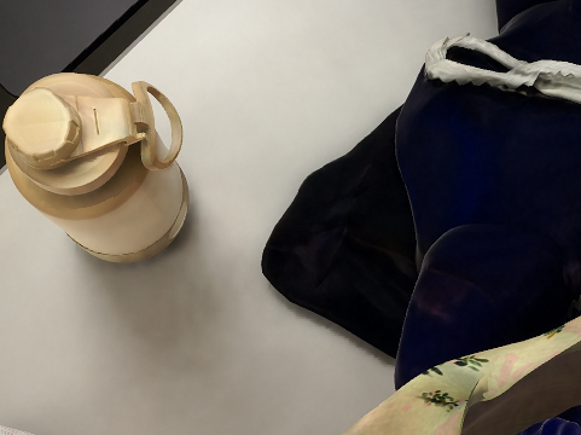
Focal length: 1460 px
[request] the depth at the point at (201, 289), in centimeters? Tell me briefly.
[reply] Its depth is about 107.0 centimeters.
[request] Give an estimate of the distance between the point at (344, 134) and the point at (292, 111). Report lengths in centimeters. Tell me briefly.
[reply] I'd say 4.2 centimeters.
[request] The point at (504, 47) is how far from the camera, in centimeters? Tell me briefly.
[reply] It's roughly 99.7 centimeters from the lens.
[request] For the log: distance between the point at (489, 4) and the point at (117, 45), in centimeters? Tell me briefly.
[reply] Roughly 105.4 centimeters.
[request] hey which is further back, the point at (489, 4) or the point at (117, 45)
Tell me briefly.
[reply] The point at (117, 45) sits farther back.
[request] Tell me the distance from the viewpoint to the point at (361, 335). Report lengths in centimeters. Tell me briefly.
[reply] 103.7 centimeters or so.
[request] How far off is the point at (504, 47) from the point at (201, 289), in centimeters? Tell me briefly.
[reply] approx 27.9 centimeters
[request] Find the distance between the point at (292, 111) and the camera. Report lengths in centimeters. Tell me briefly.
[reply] Its depth is about 108.9 centimeters.
